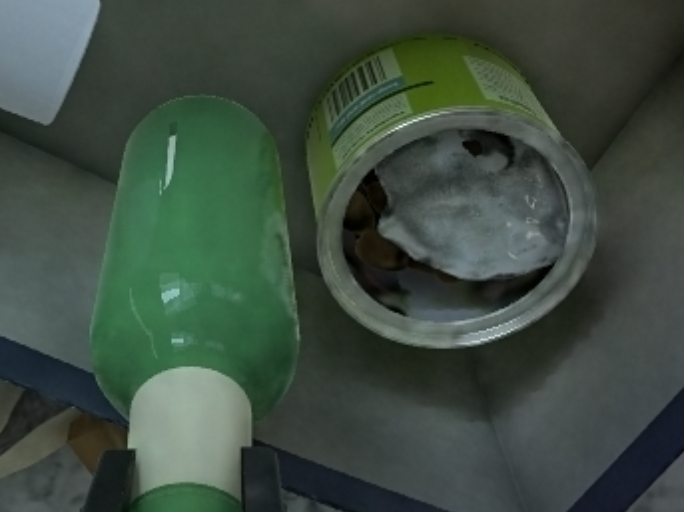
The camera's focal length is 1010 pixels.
Prompt: Please report the left/right offset of the white plastic cup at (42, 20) from the gripper.
A. 4.7 centimetres right
B. 4.7 centimetres left
Response: B

Prompt: If we only count the gripper's forward direction, how far is the white plastic cup from the fingertips?
A. 11.2 centimetres
B. 22.8 centimetres
Response: A

Prompt: Along the gripper frame's vertical axis, how far is the white plastic cup from where the gripper points?
A. 9.6 centimetres up
B. 9.6 centimetres down
Response: A

